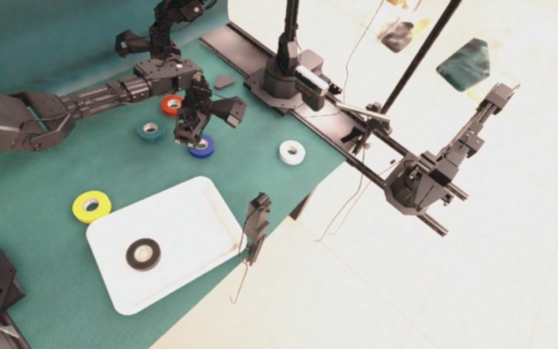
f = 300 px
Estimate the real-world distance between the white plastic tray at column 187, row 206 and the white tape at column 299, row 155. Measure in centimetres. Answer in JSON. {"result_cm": 34.9}
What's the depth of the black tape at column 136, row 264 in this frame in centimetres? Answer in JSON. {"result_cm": 65.2}
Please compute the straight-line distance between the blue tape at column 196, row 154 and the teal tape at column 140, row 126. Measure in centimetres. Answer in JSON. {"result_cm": 17.9}
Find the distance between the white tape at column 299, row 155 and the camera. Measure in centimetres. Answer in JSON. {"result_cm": 90.2}
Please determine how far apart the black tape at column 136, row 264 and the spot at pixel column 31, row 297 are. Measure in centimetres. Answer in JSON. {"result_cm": 19.8}
